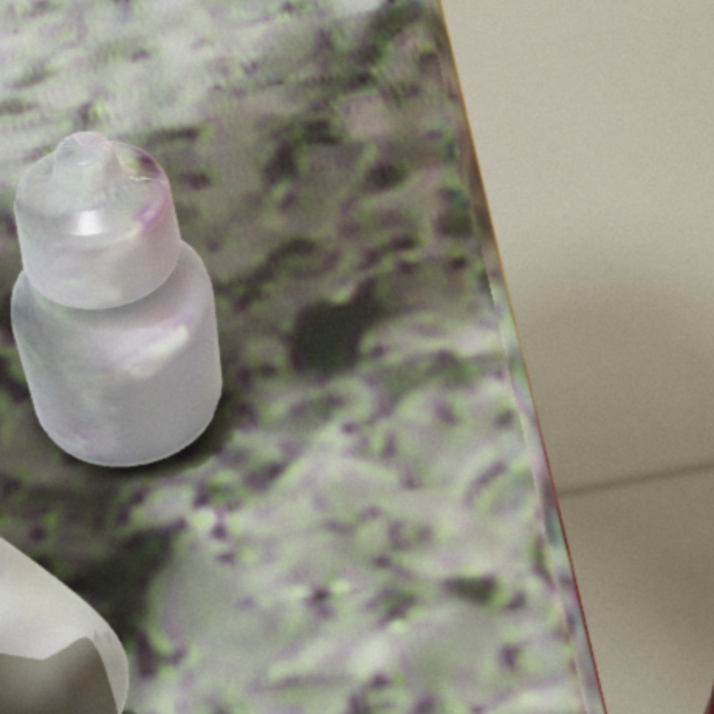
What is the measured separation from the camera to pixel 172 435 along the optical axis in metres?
0.46

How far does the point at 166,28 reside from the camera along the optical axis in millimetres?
533

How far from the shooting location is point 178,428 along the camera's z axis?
0.46m

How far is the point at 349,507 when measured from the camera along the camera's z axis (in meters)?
0.45

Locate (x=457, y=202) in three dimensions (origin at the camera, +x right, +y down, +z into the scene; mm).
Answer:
(16, -25, 497)

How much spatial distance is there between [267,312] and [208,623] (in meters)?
0.06

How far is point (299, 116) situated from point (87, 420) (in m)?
0.08

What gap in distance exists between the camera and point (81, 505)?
45.7 cm

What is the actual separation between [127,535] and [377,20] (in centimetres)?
11.9

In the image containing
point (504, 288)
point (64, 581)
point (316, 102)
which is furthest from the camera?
point (316, 102)

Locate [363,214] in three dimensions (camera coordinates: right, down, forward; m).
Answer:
(0.001, -0.023, 0.496)

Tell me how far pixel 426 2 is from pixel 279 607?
134 mm

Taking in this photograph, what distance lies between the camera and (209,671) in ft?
1.42

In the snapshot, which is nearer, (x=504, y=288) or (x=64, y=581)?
(x=64, y=581)

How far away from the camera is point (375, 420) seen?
0.47m

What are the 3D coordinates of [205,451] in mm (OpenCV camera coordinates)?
(-22, 14, 463)

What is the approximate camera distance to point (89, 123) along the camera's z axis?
517 millimetres

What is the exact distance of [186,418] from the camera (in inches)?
18.04

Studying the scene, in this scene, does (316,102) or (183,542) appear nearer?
(183,542)

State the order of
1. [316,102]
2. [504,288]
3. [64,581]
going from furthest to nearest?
[316,102]
[504,288]
[64,581]

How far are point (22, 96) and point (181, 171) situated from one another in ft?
0.11

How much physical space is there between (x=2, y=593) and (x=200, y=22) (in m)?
0.16

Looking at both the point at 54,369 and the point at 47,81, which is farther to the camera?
the point at 47,81
